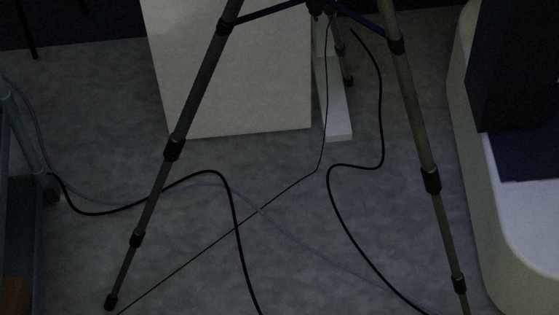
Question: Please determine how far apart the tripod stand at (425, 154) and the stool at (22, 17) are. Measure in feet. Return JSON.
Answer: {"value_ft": 4.1}

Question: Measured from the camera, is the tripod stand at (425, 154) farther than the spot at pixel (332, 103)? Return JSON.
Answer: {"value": false}

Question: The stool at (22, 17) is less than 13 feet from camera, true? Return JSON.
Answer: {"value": true}

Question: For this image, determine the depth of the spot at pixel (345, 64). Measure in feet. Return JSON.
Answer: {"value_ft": 7.8}

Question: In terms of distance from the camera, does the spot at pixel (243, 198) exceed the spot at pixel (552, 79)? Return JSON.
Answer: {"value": true}

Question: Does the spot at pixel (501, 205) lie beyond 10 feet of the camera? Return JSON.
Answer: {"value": false}

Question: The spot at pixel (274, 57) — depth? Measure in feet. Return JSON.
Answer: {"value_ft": 7.2}

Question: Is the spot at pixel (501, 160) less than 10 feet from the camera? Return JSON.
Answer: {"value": true}

